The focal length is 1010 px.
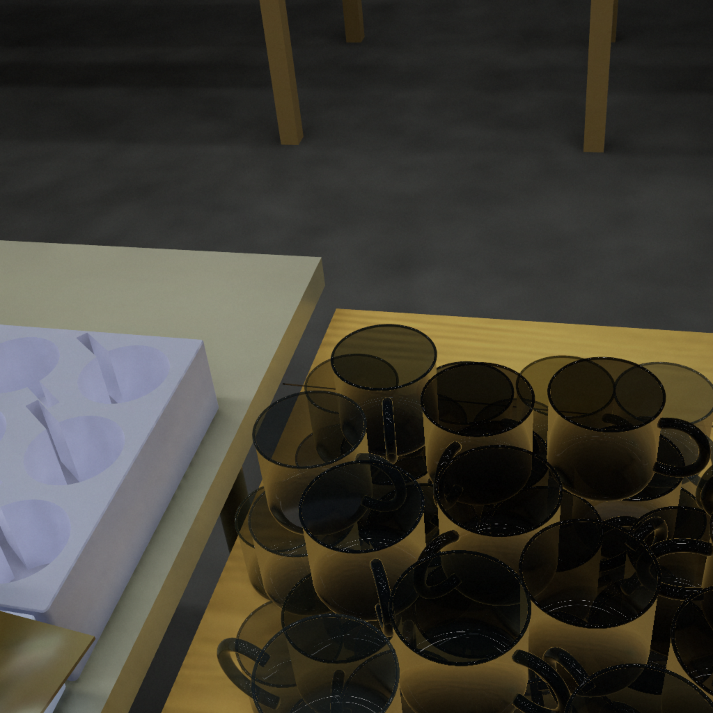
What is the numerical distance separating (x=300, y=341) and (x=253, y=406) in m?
1.363

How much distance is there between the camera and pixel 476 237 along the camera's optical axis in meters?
2.279

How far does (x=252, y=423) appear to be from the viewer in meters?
0.670

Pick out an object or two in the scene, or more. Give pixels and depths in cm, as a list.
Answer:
- mug (619,433): 45.6 cm

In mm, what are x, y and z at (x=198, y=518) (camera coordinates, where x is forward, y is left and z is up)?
(591, 93, -95)

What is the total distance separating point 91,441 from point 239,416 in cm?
10.2

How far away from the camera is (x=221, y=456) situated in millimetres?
625

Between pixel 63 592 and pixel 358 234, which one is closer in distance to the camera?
pixel 63 592

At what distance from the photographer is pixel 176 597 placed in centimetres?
56.8

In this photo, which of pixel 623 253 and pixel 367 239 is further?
pixel 367 239

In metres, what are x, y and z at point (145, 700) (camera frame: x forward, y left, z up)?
(1.401, 0.294, -0.479)

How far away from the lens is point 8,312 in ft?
2.549

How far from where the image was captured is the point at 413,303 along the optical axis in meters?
2.099

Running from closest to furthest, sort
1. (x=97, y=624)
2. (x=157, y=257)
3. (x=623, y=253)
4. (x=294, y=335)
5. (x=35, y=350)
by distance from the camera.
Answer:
1. (x=97, y=624)
2. (x=35, y=350)
3. (x=294, y=335)
4. (x=157, y=257)
5. (x=623, y=253)

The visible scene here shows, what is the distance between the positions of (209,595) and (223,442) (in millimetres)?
963

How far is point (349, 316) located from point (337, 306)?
131.5 centimetres

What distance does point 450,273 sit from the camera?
217.5 cm

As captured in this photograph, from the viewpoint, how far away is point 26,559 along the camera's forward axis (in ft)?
1.812
